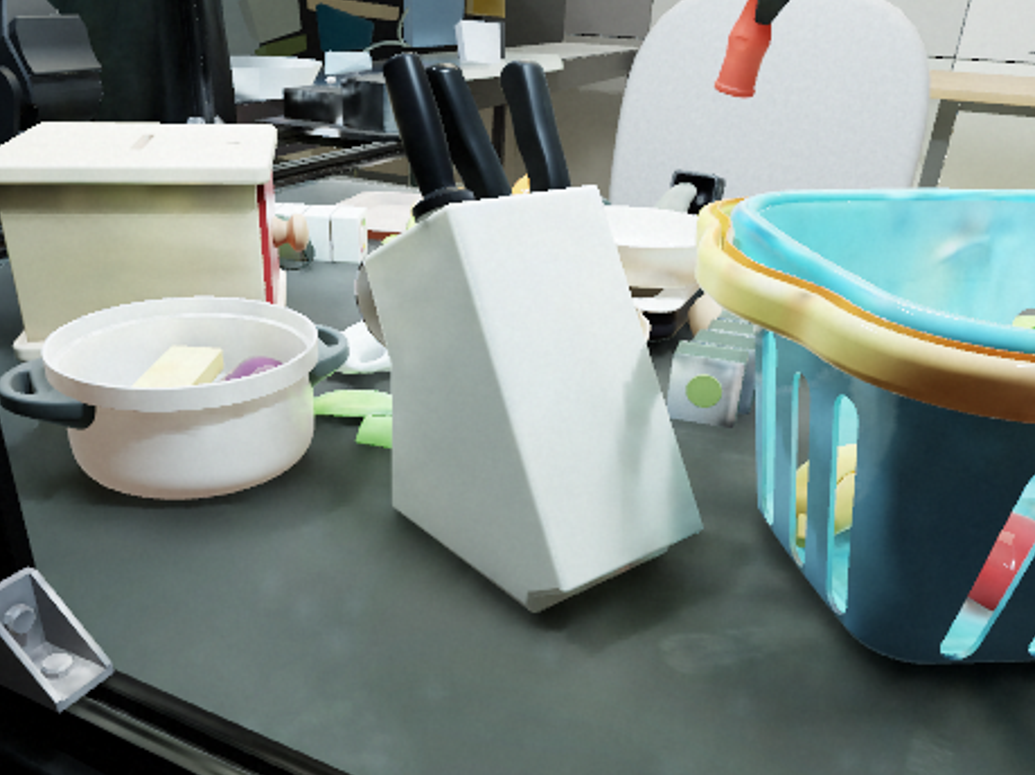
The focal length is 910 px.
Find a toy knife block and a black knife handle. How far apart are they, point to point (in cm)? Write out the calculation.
Toy knife block: pixel (546, 303), depth ~ 32.0 cm
Black knife handle: pixel (535, 125), depth ~ 34.1 cm
Gap across the image ~ 7.1 cm
Depth gap = 34.1 - 32.0 = 2.1 cm
Straight-line distance = sqrt(gap across the image**2 + depth gap**2) = sqrt(7.1**2 + 2.1**2) = 7.4 cm
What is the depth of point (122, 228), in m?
0.500
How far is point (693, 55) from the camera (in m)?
1.390
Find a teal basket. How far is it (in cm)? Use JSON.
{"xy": [952, 361], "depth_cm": 22.2}
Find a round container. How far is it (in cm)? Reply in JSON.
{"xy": [161, 438], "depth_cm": 37.0}
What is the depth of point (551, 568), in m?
0.310
